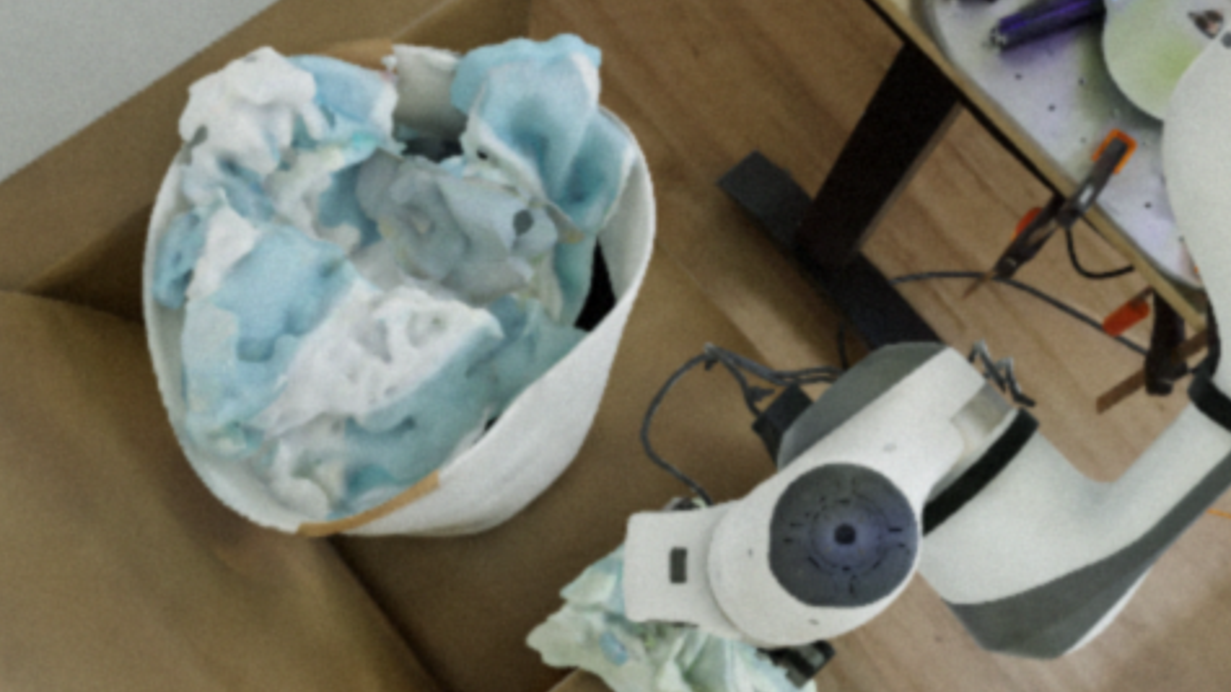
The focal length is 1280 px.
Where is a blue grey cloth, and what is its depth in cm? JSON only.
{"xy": [418, 219], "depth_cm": 105.4}
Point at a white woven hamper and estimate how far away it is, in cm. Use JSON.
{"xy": [478, 496], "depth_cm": 112.9}
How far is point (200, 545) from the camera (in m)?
1.02
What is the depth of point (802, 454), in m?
0.66
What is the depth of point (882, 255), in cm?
190.1
